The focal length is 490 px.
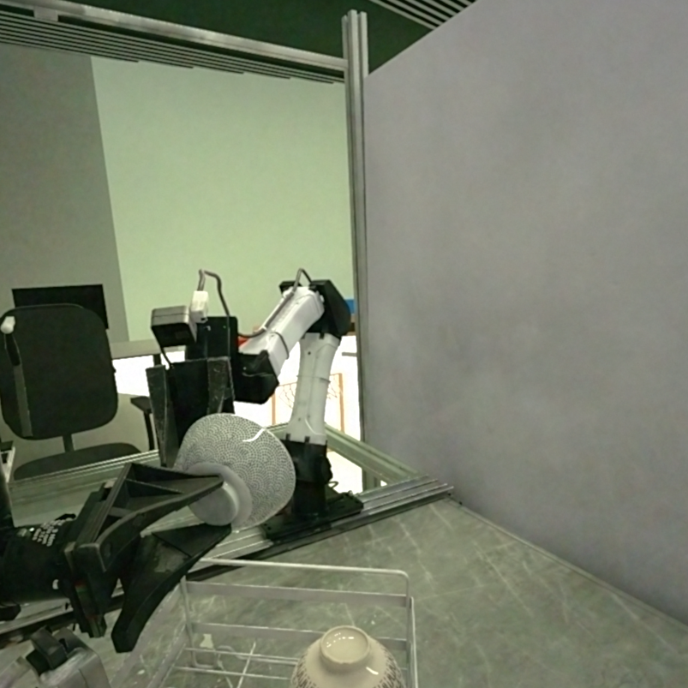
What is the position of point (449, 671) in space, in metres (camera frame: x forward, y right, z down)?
(0.531, 0.119, 0.373)

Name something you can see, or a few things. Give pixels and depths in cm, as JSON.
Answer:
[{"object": "grey bowl", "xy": [254, 494], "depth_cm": 40.8}, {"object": "white wire dish rack", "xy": [237, 631], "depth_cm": 52.8}]

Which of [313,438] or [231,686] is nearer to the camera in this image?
[231,686]

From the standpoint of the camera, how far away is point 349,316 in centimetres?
90.0

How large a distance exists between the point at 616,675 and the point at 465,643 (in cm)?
15.9

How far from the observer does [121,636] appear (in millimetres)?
318

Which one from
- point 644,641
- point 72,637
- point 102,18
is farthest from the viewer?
point 102,18

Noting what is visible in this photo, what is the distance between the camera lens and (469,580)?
69.4cm

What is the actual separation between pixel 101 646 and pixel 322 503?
0.401 meters

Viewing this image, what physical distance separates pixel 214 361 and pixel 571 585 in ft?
1.917

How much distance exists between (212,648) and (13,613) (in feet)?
0.983

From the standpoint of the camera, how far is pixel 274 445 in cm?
42.7

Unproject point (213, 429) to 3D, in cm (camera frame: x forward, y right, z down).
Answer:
(42.2, -11.7, 7.7)

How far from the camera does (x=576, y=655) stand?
21.78 inches

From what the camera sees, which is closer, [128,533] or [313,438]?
[128,533]

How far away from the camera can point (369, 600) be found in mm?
502

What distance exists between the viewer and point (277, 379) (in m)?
0.715

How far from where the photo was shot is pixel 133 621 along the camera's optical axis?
0.326m
